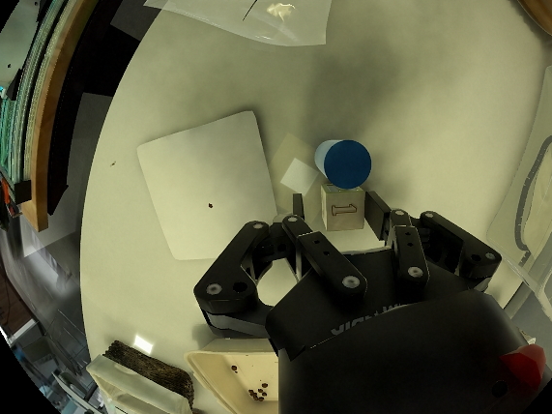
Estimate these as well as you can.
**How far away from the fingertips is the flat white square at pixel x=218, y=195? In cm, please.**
10 cm

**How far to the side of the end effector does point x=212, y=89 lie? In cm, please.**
left 10 cm

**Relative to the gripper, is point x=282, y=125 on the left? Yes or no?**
yes

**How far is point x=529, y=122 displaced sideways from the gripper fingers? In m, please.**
right 0.29 m

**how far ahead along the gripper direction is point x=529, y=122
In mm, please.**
27 mm

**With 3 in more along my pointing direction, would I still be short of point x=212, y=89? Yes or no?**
no

